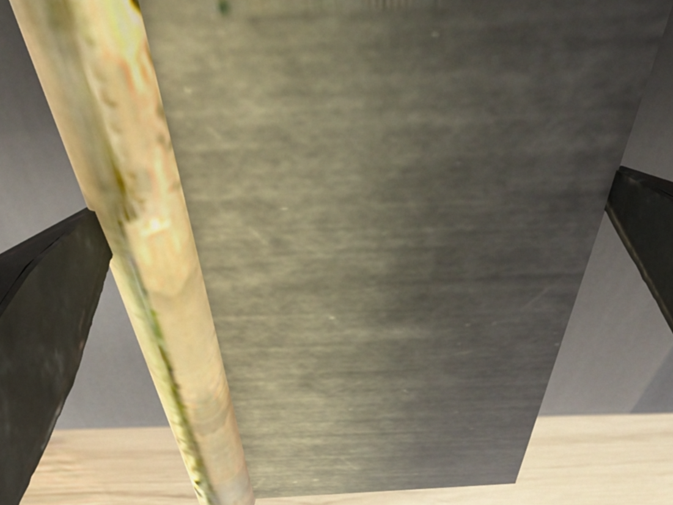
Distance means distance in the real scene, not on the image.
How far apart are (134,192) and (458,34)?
5.6cm

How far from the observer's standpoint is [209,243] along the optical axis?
134 mm

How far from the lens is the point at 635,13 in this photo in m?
0.100

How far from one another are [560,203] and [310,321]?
0.058 metres

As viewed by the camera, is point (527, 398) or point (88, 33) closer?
point (88, 33)

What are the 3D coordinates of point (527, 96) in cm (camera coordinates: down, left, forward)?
(-2.4, -3.0, 11.0)

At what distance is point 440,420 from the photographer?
18.6 cm

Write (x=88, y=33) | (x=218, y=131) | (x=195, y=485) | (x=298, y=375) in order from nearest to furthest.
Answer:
(x=88, y=33) < (x=218, y=131) < (x=298, y=375) < (x=195, y=485)

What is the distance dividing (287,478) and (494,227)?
4.57 inches

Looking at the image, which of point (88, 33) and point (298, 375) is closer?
point (88, 33)

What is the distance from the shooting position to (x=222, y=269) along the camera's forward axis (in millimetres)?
140

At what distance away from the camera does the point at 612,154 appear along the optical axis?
11.9 centimetres

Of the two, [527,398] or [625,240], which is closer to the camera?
[625,240]

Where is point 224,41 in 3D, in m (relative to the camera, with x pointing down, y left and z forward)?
(-0.030, 0.016, 0.102)

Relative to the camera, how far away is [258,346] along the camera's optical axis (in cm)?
16.0

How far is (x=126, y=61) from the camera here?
0.099 metres

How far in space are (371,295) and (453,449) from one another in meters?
0.074

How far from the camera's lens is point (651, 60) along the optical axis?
0.106 m

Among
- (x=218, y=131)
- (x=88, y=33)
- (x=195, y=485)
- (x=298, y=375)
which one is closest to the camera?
(x=88, y=33)

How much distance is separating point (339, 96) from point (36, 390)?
60 millimetres

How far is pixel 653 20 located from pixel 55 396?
0.099m

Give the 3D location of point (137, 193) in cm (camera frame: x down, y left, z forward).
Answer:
(-1.0, 3.2, 11.5)

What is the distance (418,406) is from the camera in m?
0.180
